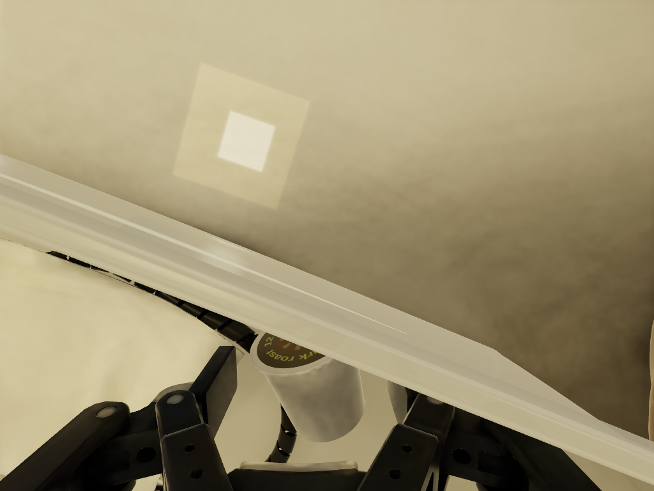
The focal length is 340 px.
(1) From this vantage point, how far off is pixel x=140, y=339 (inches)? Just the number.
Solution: 7
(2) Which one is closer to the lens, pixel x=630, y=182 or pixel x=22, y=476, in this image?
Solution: pixel x=22, y=476
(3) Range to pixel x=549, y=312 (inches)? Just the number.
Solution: 7
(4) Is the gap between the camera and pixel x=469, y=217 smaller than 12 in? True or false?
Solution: True.
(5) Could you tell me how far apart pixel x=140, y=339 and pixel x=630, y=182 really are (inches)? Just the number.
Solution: 10
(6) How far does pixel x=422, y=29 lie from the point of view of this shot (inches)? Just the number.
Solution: 6
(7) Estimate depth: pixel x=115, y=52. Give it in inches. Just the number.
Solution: 6
